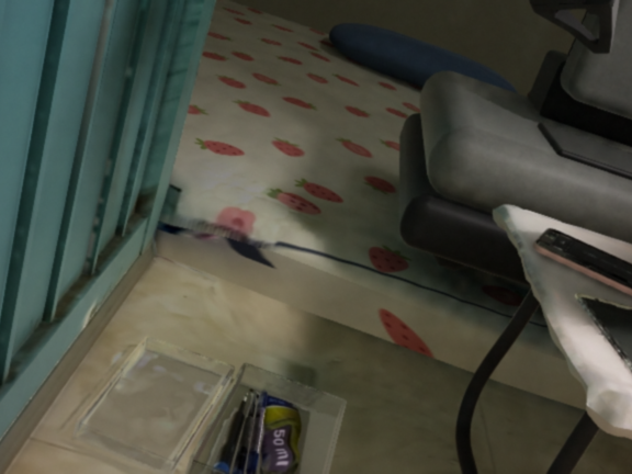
- measured depth of the opened phone housing located at (565, 250): 28.7 in.
- direct distance the opened phone housing located at (565, 250)–the clear plastic box located at (160, 397): 16.1 in.
- range to the glue tube located at (283, 459): 27.3 in.
- the clear plastic box located at (160, 397) depth (from camera): 29.3 in.
